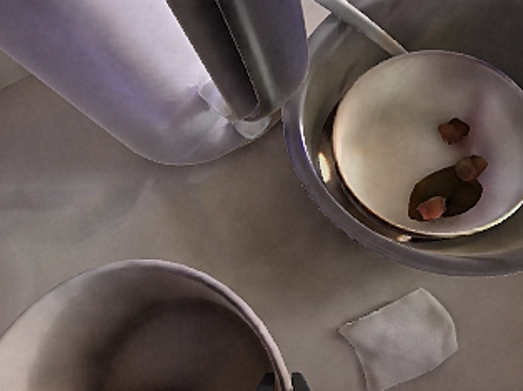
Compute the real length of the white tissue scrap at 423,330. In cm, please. about 7.5 cm
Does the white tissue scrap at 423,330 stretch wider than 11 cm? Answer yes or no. no
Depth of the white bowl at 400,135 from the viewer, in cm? about 22.8 cm
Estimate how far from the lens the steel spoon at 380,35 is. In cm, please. about 20.7 cm
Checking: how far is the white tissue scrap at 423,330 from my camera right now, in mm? about 211 mm
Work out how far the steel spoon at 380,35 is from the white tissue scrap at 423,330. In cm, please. about 21.6 cm
